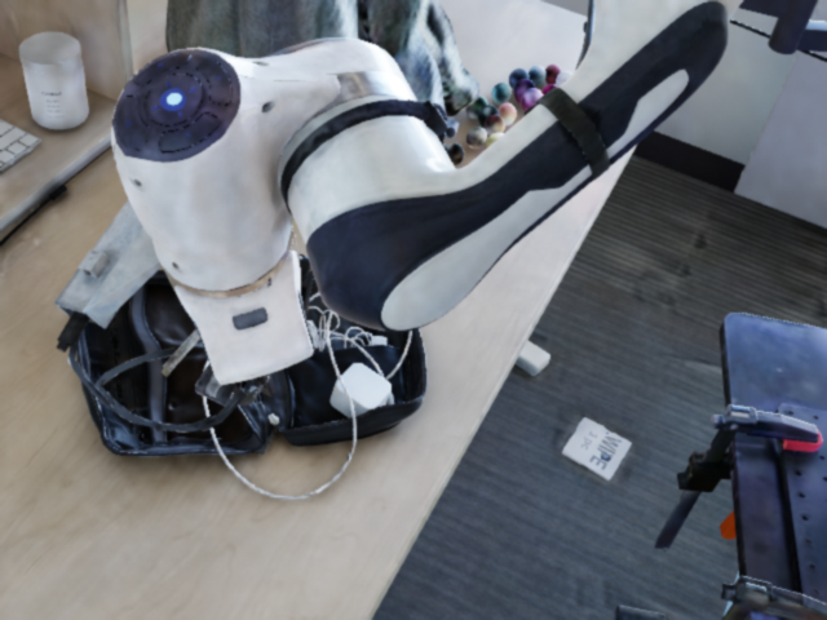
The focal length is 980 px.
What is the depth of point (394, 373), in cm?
97.6
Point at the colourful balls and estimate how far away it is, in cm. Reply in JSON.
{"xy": [494, 122], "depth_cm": 126.7}
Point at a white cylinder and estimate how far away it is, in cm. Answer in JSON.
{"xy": [66, 107], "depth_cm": 114.2}
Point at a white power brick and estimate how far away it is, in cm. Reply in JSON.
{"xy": [376, 393], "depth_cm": 92.8}
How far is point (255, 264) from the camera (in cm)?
59.6
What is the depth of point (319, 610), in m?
0.81
